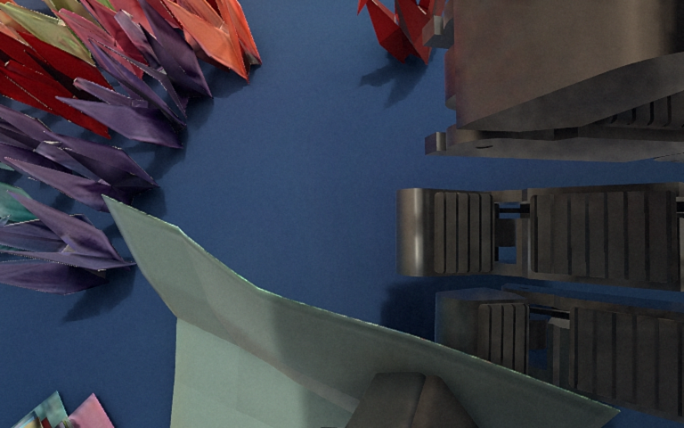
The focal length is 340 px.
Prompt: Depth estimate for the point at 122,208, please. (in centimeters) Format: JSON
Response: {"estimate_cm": 10.3}

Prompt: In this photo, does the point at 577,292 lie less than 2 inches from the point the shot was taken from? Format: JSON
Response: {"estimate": false}

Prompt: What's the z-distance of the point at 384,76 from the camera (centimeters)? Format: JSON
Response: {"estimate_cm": 22.1}

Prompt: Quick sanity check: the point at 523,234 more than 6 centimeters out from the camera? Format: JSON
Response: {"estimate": true}

